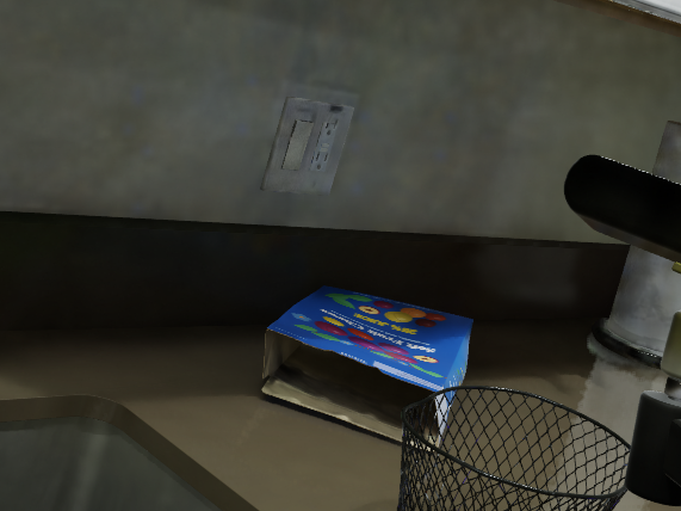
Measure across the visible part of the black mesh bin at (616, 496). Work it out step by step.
Physical size ≈ 16.8 cm
Opposite edges: (400, 480), (618, 501)
Size in pixels = √((618 - 400)² + (501 - 480)²) = 219 px
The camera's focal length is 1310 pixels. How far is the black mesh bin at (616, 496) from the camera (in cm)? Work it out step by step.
Depth = focal length × physical size / size in pixels = 1310 × 16.8 / 219 = 100.5 cm
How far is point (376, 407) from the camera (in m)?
1.259
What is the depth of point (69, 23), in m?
1.147
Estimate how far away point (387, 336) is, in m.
1.323
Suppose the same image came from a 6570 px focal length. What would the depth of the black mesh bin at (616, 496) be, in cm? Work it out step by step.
Depth = focal length × physical size / size in pixels = 6570 × 16.8 / 219 = 504.0 cm
